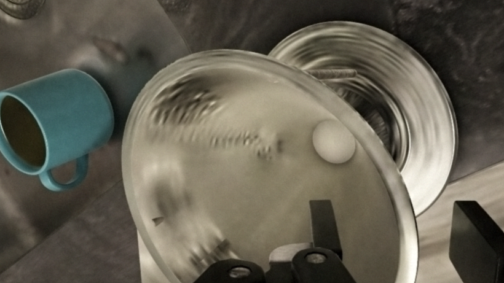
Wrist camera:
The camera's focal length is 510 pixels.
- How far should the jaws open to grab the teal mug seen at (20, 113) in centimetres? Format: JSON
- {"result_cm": 11.1}
